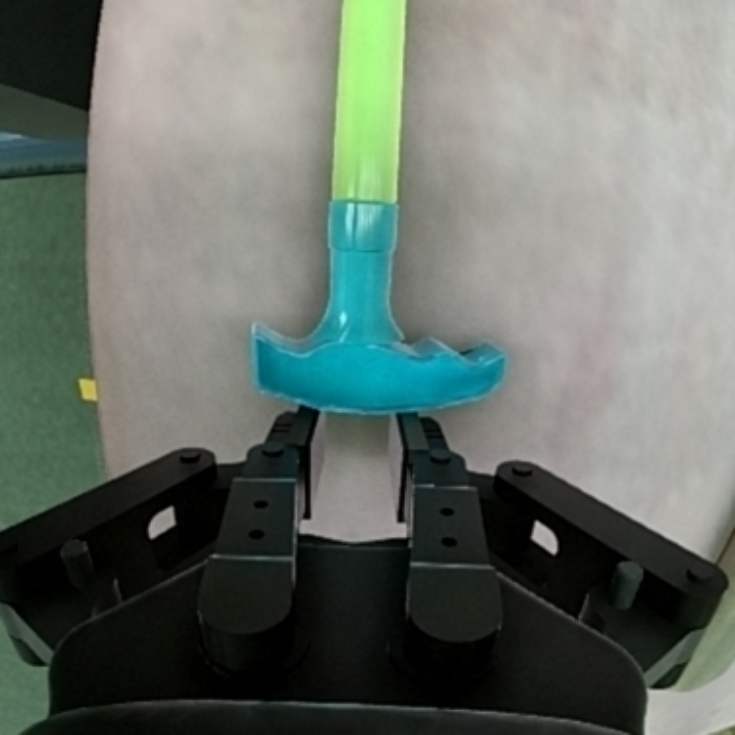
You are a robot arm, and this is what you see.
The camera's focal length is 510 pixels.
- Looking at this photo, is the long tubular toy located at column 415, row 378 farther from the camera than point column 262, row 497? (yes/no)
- Yes
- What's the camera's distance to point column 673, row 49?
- Roughly 13.0 centimetres
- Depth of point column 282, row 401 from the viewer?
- Roughly 16.5 centimetres
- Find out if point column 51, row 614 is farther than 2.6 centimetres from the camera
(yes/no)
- Yes
